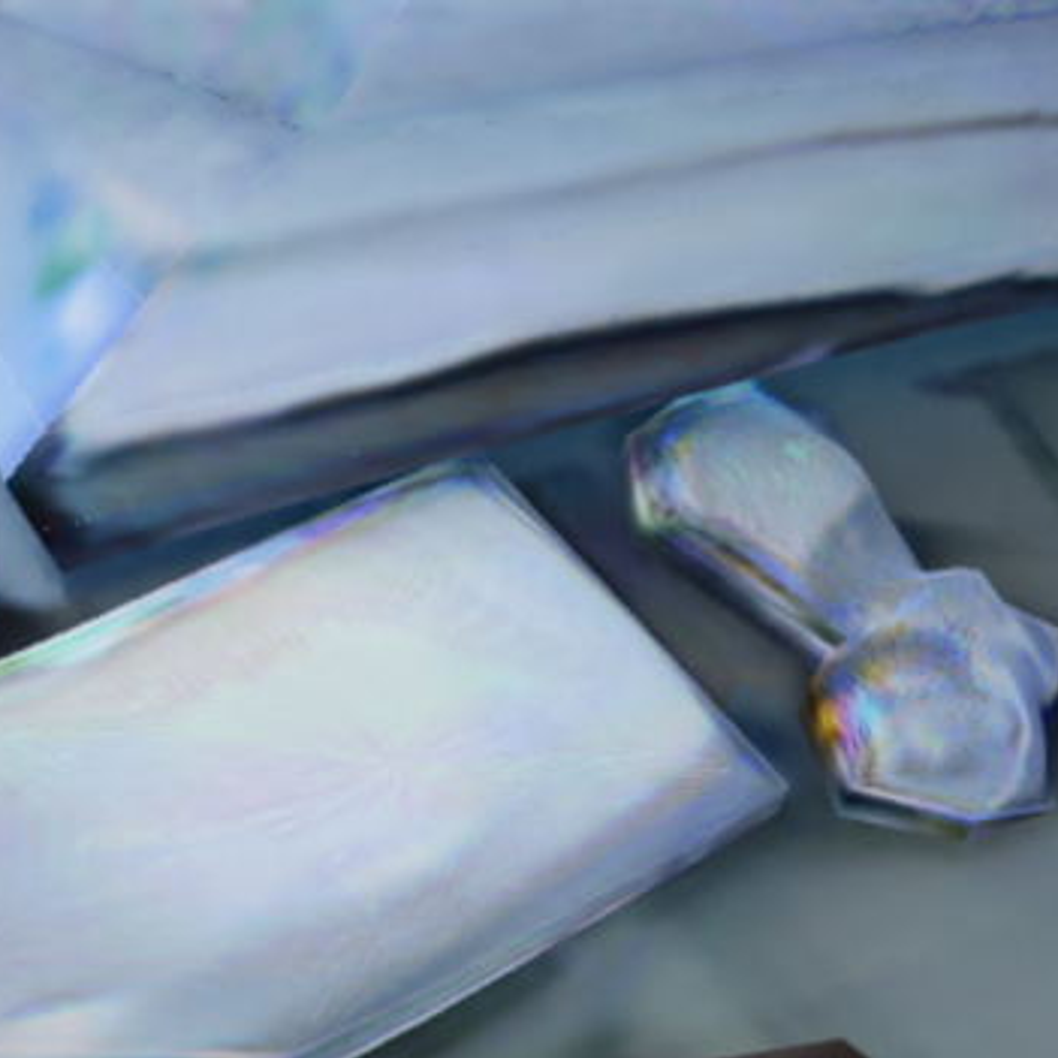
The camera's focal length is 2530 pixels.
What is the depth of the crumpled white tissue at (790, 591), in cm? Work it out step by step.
Actual size ≈ 13.6 cm
Edges: (621, 459), (1054, 797)
Size in pixels = √((1054 - 621)² + (797 - 459)²) = 549 px
Depth = focal length × actual size / size in pixels = 2530 × 13.6 / 549 = 62.7 cm
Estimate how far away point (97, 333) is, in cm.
53.4
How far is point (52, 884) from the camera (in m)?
0.484
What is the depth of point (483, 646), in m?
0.550
